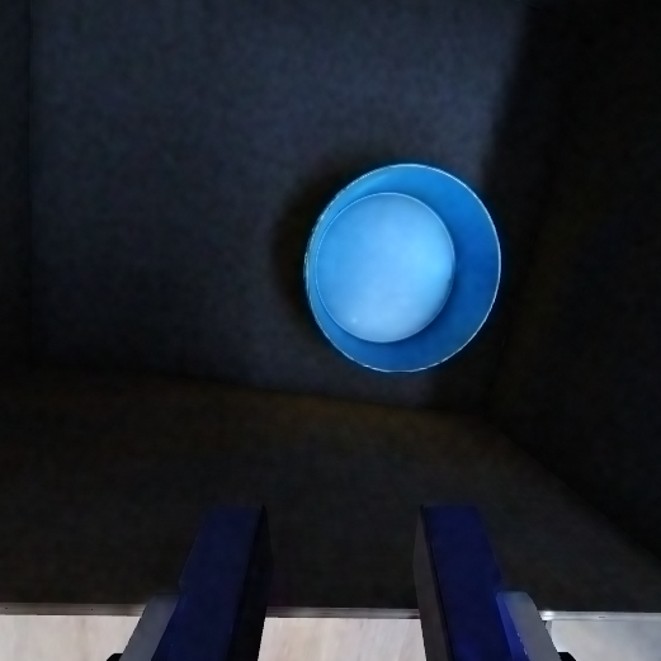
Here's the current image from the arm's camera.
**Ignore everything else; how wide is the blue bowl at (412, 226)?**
11.7 cm

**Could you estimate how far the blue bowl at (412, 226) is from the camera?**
28.2 cm

